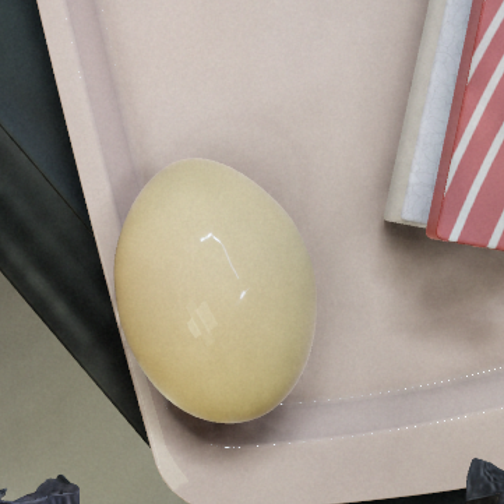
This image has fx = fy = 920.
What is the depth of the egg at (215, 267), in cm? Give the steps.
Physical span ≈ 5.4 cm
Opposite edges: (215, 160), (215, 421)
Span in the image = 421 − 160 = 261 px
Depth = focal length × physical span / span in the image = 920 × 5.4 / 261 = 19.0 cm
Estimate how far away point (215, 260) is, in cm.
17.9
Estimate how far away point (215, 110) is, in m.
0.22
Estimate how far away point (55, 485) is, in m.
0.14
